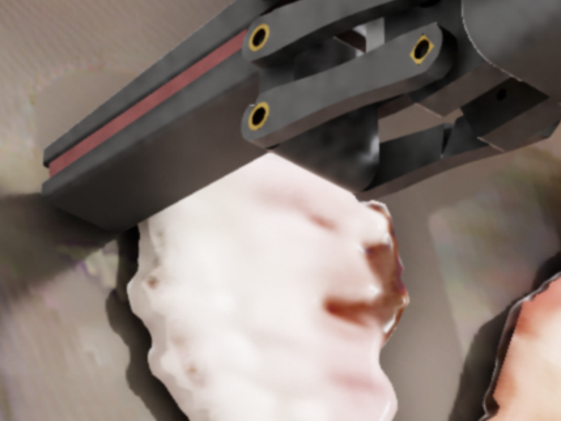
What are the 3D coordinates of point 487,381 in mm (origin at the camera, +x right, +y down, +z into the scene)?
(47, 39, 527)

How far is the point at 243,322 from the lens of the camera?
1.706ft

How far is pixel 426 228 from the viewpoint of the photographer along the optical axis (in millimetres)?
547

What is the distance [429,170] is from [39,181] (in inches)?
4.65

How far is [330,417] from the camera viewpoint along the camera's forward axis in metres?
0.51

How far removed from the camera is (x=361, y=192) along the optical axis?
475mm

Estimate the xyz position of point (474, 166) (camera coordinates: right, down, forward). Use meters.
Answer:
(0.046, -0.011, 0.558)

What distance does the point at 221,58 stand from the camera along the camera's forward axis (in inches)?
19.30

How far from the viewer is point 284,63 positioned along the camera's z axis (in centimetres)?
46.9

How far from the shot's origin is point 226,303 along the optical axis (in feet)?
1.71

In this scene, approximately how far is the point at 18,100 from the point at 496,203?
0.383ft

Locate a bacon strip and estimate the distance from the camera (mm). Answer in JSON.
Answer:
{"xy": [285, 311], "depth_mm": 521}

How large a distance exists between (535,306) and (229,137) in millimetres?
84

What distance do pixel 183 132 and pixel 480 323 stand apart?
8.8 cm

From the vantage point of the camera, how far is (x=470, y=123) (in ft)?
1.46
